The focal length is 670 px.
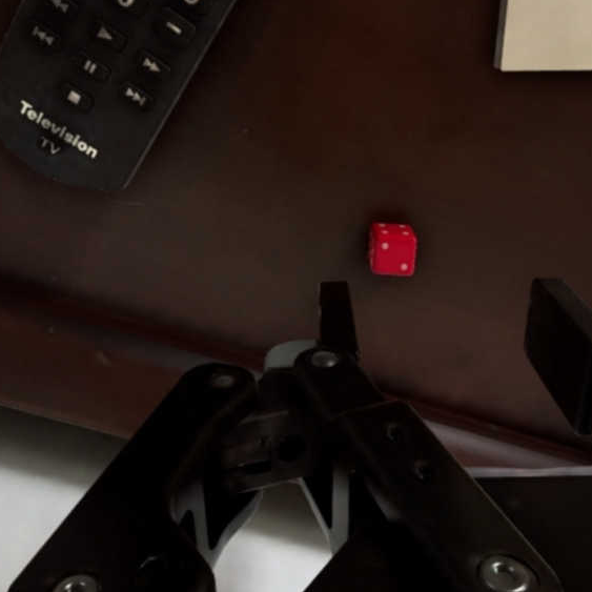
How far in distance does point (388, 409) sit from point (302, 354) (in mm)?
28

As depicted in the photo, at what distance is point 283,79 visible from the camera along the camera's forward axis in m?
0.22

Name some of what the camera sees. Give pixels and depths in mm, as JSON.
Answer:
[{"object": "black remote", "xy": [100, 27], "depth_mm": 186}, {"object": "small red die", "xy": [399, 252], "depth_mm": 228}]

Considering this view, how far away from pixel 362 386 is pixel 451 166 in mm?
137

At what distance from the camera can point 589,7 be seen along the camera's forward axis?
0.663 feet

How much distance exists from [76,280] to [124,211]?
33 mm

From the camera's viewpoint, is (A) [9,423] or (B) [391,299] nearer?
(B) [391,299]

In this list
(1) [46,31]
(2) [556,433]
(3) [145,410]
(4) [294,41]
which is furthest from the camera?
(2) [556,433]

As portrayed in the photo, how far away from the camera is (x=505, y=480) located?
0.10m

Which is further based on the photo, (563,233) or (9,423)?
(9,423)

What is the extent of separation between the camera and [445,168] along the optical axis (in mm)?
232

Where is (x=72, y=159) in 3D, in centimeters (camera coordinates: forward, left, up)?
(20.2, 6.7, 4.1)

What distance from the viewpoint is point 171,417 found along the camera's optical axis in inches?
4.30

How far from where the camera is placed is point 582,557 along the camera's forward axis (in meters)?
0.08

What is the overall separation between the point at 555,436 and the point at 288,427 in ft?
0.63

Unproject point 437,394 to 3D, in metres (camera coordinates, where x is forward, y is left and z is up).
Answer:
(0.269, -0.056, -0.039)

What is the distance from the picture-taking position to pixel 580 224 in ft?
0.79

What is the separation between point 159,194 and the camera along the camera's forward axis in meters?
0.23
